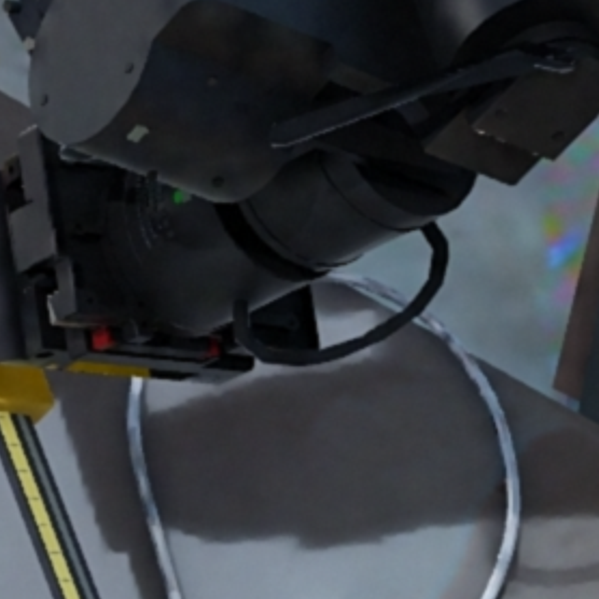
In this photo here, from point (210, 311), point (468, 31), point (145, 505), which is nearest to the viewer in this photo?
point (468, 31)

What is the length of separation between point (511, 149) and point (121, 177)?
14.1 cm

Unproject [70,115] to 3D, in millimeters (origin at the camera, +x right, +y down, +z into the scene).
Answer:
(-64, -51, 1515)

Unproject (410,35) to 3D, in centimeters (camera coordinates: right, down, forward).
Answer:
(3.2, -7.5, 154.8)

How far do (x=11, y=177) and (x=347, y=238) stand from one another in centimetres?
12.2

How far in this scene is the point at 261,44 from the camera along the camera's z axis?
1.507m

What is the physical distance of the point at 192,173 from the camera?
1.525 meters

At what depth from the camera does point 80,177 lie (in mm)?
1615

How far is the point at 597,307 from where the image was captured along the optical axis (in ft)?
9.315

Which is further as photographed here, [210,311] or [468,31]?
[210,311]

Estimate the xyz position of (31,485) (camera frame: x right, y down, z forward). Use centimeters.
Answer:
(-8.2, 5.7, 166.7)

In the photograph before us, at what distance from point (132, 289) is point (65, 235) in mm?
26

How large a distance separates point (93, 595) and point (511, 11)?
0.259m

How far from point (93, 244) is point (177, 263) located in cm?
3.0

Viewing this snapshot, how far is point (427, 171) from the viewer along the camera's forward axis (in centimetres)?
155.4

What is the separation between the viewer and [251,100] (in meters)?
1.517

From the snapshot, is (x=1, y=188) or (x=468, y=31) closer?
(x=468, y=31)

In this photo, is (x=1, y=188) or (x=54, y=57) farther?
(x=1, y=188)

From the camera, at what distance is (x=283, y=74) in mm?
1518

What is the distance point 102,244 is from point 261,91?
11.2 centimetres

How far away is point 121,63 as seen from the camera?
4.931 ft

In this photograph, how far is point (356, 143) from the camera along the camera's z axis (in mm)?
1537

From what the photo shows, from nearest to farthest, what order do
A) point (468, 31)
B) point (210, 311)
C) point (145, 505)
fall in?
point (468, 31) < point (210, 311) < point (145, 505)
